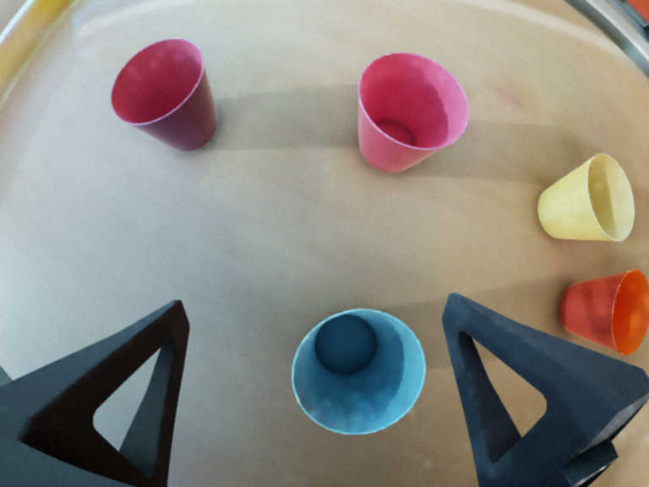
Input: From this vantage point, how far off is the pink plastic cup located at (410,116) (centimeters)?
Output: Maybe 24.7 cm.
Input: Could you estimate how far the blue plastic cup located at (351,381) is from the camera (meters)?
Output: 0.225 m or so.
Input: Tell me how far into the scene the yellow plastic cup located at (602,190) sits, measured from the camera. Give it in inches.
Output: I'd estimate 8.4 in.
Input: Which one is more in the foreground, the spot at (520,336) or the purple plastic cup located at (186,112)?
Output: That would be the spot at (520,336).
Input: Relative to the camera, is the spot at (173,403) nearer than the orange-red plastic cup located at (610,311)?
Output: Yes.
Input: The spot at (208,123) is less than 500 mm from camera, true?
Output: Yes.
